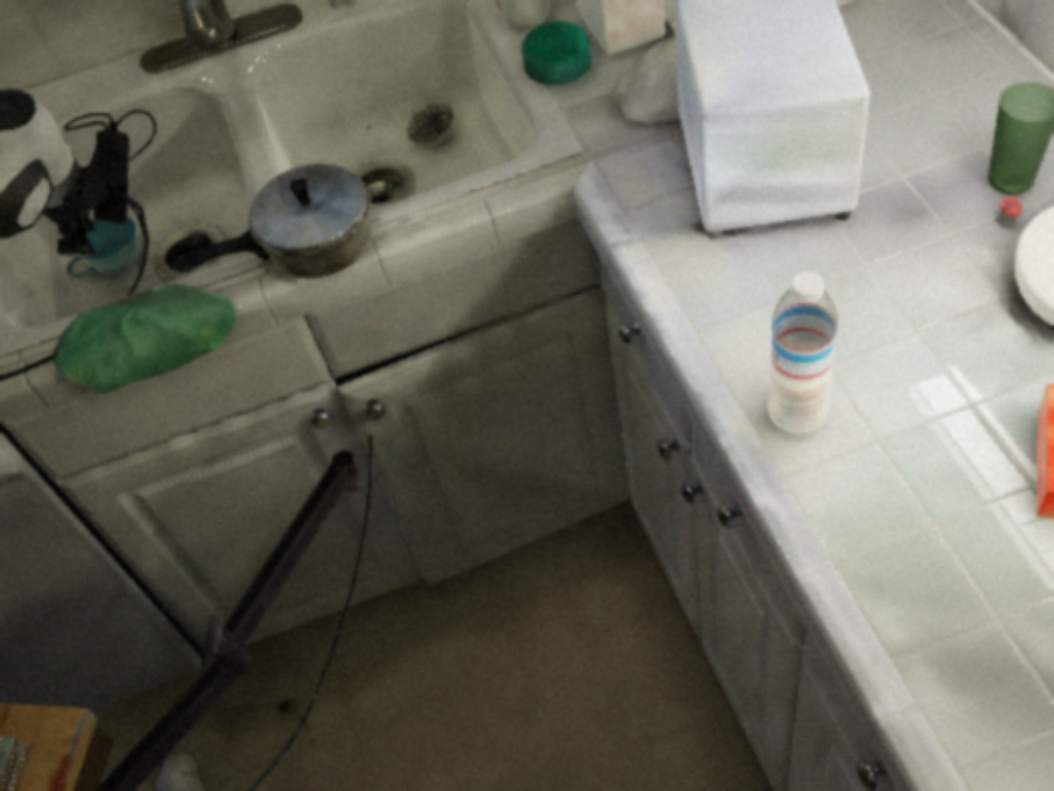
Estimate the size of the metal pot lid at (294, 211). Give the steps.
True size: about 15.4 cm
Endpoints: (249, 223), (366, 194)
Apparent size = sqrt((366 - 249)^2 + (223 - 194)^2) = 121 px
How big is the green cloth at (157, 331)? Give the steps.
True size: about 23.7 cm
Endpoints: (53, 366), (234, 306)
Apparent size = sqrt((234 - 53)^2 + (366 - 306)^2) = 191 px
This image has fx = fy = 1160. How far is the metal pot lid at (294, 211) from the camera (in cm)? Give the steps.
Distance from the camera = focal length * true size / apparent size = 1160 * 15.4 / 121 = 147.6 cm
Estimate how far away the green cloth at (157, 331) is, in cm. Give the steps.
Distance from the camera = focal length * true size / apparent size = 1160 * 23.7 / 191 = 143.9 cm
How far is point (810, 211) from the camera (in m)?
1.398
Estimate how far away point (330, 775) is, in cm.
205.0
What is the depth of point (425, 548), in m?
2.038
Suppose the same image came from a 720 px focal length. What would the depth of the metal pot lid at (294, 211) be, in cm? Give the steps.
Distance from the camera = focal length * true size / apparent size = 720 * 15.4 / 121 = 91.6 cm
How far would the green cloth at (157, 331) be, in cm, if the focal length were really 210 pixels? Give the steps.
Distance from the camera = focal length * true size / apparent size = 210 * 23.7 / 191 = 26.1 cm
